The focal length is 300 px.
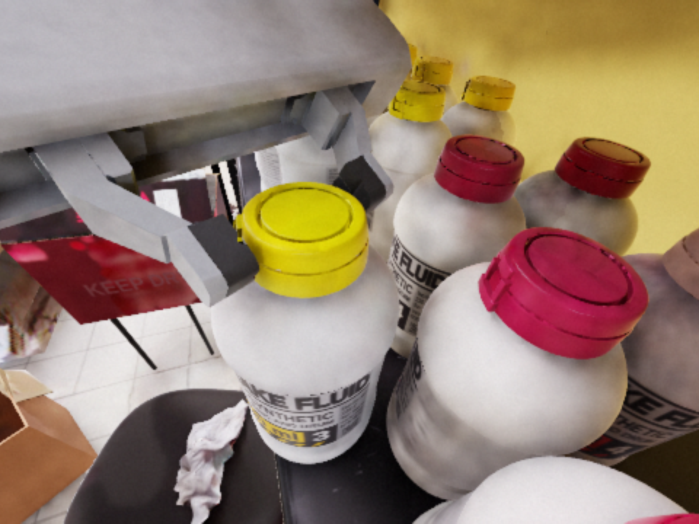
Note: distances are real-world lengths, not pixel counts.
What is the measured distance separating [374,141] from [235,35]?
0.499 ft

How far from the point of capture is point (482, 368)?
0.304 ft

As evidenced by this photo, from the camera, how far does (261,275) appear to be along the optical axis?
3.69 inches

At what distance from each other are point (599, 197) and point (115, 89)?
0.706 feet

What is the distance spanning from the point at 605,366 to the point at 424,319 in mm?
60

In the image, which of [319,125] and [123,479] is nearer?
[319,125]

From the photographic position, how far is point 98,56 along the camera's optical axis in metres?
0.07

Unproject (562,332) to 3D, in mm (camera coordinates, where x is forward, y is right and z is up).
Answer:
(78, 60, -20)

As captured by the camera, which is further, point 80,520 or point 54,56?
point 80,520

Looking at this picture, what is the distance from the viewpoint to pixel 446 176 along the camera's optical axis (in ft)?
0.48

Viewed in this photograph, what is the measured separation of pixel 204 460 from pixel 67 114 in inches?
32.89

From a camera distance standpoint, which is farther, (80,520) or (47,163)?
(80,520)

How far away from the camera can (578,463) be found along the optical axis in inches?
3.04

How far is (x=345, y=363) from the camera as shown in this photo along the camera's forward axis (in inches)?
3.99

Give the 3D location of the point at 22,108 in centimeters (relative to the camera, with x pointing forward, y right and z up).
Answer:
(6.5, -6.5, 3.1)

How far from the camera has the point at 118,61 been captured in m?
0.08

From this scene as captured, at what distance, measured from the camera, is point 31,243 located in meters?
0.82
